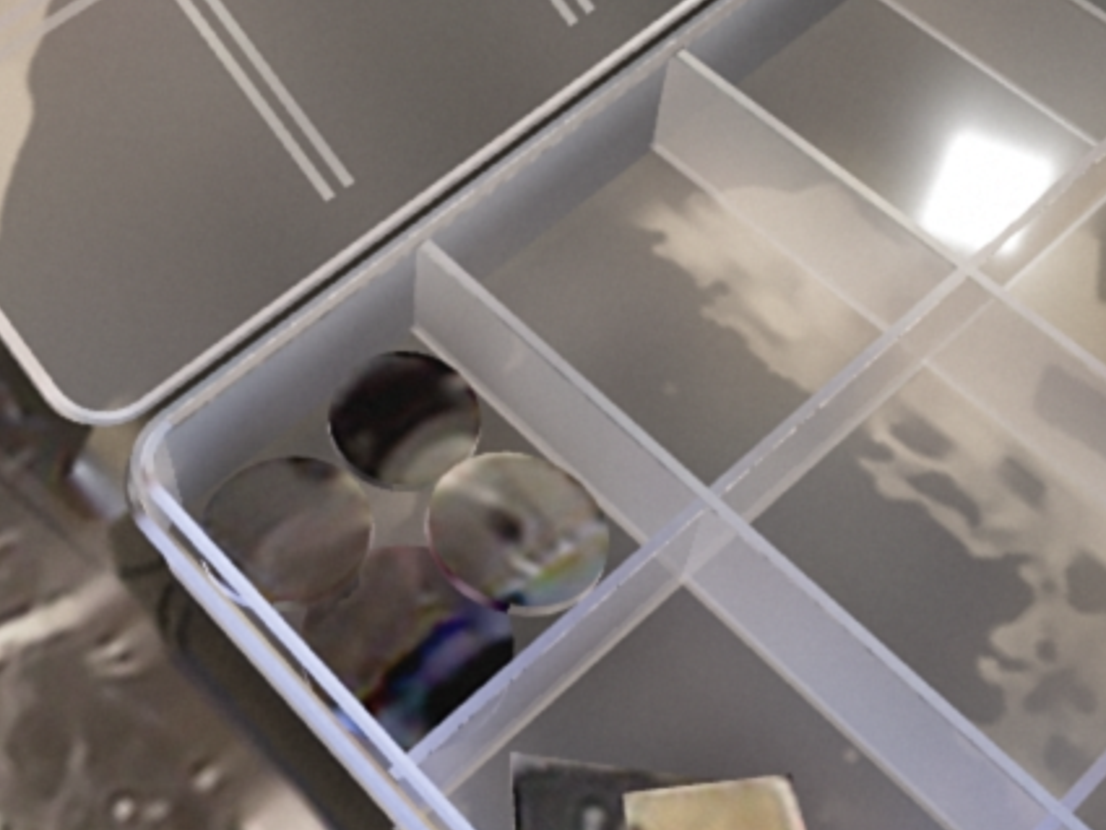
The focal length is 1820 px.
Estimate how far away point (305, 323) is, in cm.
15.4
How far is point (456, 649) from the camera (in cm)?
15.0
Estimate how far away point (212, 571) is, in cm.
15.3
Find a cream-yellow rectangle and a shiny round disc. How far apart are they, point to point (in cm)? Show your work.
Cream-yellow rectangle: pixel (703, 823), depth ≈ 13.8 cm
Shiny round disc: pixel (534, 521), depth ≈ 15.5 cm
Difference across the image ≈ 2.3 cm
Depth difference = 15.5 - 13.8 = 1.7 cm
Distance = √(difference across the image² + depth difference²) = √(2.3² + 1.7²) = 2.9 cm
